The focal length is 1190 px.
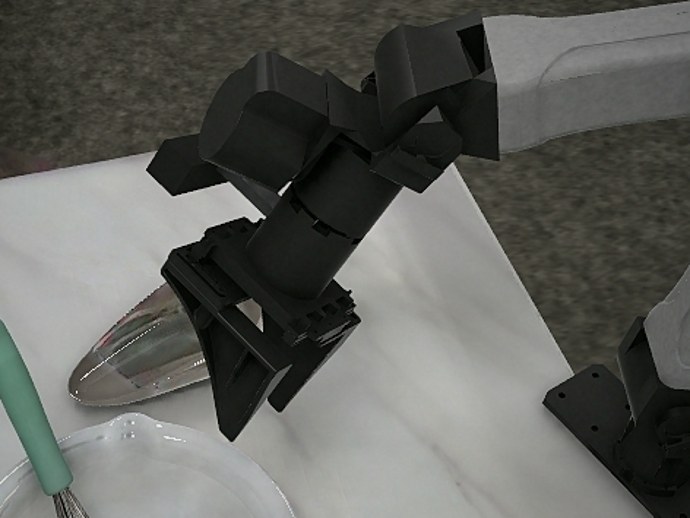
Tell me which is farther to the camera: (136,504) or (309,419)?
(309,419)

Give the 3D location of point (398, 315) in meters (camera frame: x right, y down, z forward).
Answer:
(0.048, 0.051, 1.081)

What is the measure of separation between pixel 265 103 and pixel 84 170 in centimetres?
55.9

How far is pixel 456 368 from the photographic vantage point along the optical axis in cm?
104.5

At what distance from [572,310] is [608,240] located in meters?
0.20

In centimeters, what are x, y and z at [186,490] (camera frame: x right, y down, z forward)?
(-11.3, 16.5, 84.6)

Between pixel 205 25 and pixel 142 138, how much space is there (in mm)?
379

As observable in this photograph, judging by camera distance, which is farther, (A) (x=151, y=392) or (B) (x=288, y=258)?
(A) (x=151, y=392)

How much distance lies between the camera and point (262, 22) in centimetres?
253.9

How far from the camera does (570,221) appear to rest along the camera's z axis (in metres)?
2.20

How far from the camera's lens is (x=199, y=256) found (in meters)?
0.74

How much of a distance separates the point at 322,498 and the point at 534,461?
0.18 metres

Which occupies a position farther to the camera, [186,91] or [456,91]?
[186,91]

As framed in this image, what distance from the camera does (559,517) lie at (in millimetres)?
951

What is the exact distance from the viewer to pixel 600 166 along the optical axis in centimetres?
231.4

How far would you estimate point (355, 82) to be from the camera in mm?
2427

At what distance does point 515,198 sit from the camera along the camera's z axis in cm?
223.3

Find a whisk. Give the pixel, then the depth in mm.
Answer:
(38,444), 777 mm
